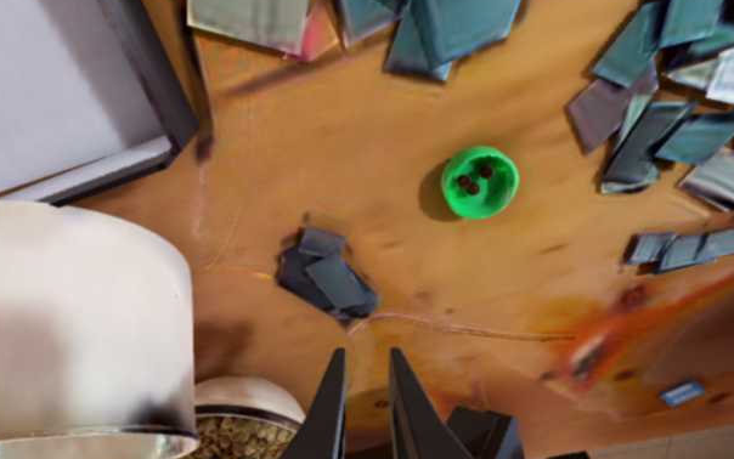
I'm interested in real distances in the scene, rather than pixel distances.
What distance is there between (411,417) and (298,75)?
12.2 cm

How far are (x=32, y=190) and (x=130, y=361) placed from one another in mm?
95

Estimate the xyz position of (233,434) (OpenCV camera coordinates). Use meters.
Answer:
(-0.069, 0.107, 0.188)

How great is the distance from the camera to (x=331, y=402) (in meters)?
0.089

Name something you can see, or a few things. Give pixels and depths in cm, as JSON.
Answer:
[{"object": "white bowl", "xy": [265, 397], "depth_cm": 19.8}, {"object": "dark scraps", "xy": [337, 289], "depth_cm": 18.6}, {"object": "teal flat scrap", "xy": [704, 136], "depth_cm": 15.2}]

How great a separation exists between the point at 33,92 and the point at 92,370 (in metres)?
0.110

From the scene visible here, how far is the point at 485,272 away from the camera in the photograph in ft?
0.633

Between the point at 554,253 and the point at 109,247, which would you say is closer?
the point at 109,247

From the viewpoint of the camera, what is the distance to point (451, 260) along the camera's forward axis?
18.8cm

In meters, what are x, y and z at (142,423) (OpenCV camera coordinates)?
(-0.065, 0.056, 0.103)

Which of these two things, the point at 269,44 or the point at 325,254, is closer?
the point at 269,44

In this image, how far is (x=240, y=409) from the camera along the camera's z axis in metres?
0.175

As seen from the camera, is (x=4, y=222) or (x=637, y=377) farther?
(x=637, y=377)

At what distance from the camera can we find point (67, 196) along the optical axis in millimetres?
121

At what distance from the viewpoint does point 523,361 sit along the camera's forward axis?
230 millimetres

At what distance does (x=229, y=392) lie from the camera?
19.3cm

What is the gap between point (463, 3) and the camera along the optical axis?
0.125 m
